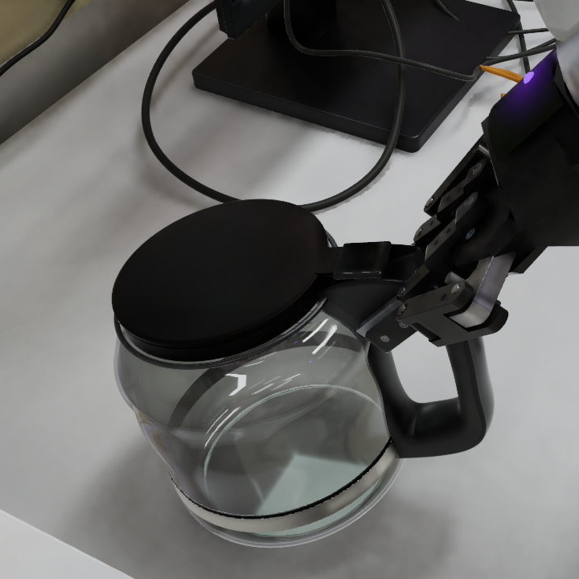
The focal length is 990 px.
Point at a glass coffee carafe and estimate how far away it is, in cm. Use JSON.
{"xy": [301, 399], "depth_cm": 49.3}
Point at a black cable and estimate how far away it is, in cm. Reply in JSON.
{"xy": [60, 18], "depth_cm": 82.8}
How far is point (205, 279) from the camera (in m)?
0.509
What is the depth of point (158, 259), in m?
0.532
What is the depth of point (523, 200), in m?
0.409
